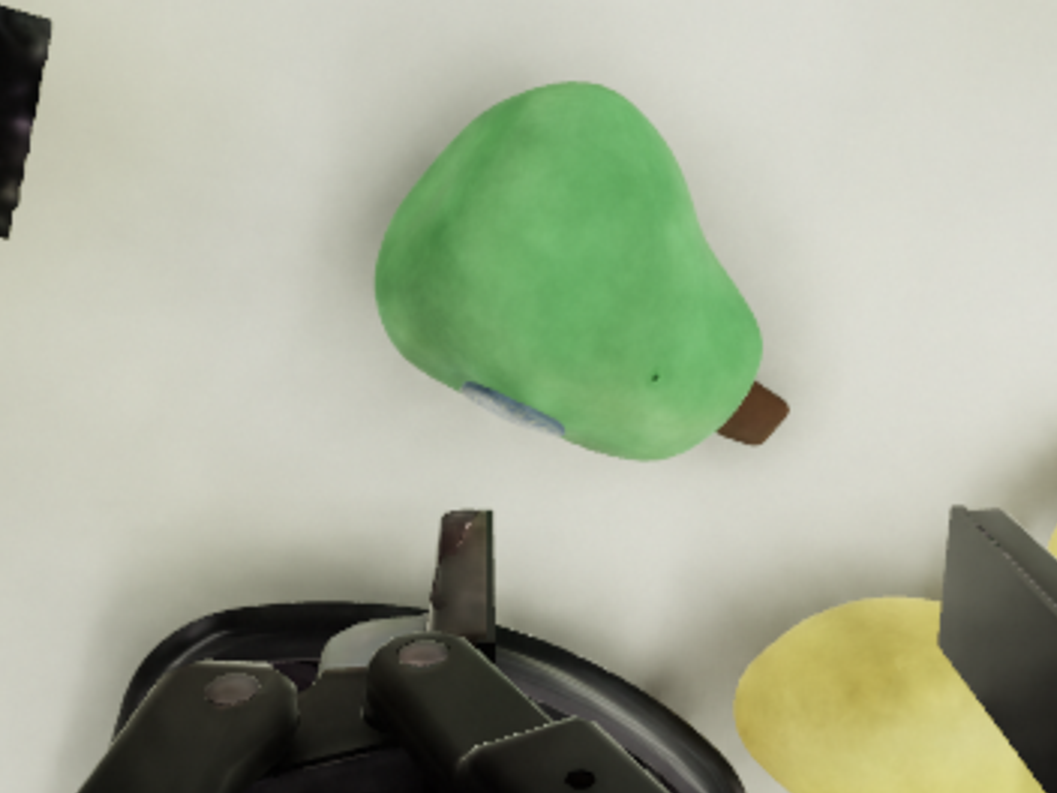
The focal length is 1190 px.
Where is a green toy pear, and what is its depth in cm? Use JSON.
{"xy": [526, 265], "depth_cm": 21.3}
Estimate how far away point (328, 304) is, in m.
0.276
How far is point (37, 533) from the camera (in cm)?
29.1
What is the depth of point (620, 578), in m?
0.296
